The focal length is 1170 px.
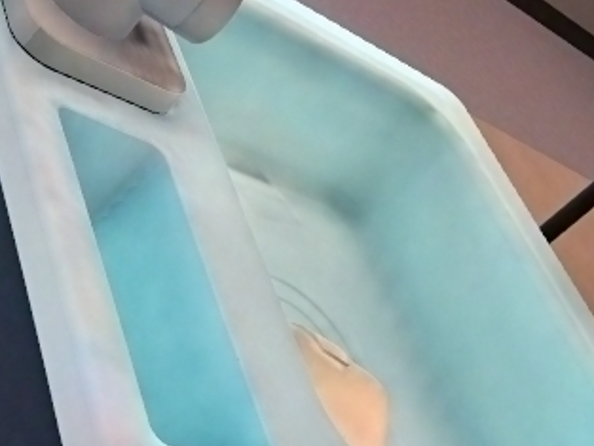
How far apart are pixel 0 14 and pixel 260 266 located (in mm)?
89

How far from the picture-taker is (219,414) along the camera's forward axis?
0.837 ft

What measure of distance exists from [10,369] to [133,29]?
0.110m

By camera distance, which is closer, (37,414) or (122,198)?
(37,414)

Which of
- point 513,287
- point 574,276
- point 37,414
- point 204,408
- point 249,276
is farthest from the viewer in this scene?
point 574,276

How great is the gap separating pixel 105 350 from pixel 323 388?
0.143 metres

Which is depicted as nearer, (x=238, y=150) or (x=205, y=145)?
(x=205, y=145)

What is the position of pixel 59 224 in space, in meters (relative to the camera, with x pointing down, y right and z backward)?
(0.000, -0.050, -0.242)

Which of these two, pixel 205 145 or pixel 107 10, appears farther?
pixel 205 145

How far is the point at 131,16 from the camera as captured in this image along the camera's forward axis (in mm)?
295

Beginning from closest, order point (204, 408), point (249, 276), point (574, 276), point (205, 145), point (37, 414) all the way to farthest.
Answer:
point (37, 414) → point (204, 408) → point (249, 276) → point (205, 145) → point (574, 276)

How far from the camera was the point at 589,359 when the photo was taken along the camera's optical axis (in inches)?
16.34

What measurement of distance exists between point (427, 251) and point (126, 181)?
0.199 meters

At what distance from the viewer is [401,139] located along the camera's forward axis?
48.8cm

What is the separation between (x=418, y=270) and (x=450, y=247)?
0.016 metres

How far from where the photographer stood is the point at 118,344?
229 millimetres

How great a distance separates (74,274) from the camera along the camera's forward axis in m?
0.234

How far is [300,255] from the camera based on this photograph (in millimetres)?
447

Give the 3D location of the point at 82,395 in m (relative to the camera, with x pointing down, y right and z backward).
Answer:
(0.032, -0.040, -0.216)

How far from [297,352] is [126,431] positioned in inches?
2.74

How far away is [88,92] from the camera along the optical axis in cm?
28.8

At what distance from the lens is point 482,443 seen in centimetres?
42.8

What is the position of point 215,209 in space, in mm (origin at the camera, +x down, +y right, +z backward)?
(-3, -21, -294)
